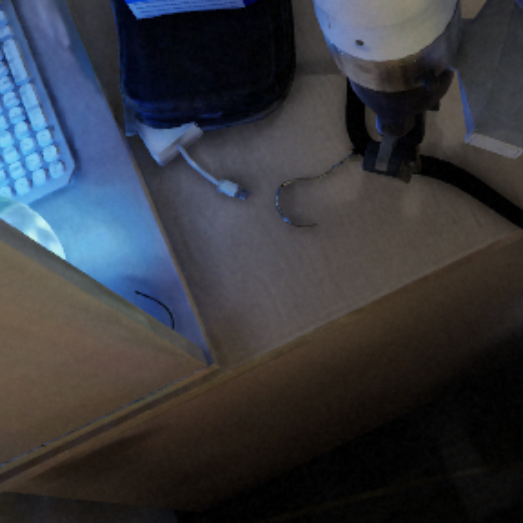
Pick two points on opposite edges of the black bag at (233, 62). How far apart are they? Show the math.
Actual size ≈ 15.5 cm
Opposite edges: (120, 68), (295, 59)
Size in the image = √((295 − 120)² + (68 − 59)²) = 175 px
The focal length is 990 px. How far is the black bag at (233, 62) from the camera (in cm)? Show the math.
Distance = focal length × actual size ÷ size in the image = 990 × 15.5 ÷ 175 = 87.7 cm
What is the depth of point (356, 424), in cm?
144.2
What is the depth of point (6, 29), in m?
0.930
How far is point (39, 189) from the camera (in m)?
0.884
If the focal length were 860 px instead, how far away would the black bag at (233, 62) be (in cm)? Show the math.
Distance = focal length × actual size ÷ size in the image = 860 × 15.5 ÷ 175 = 76.2 cm
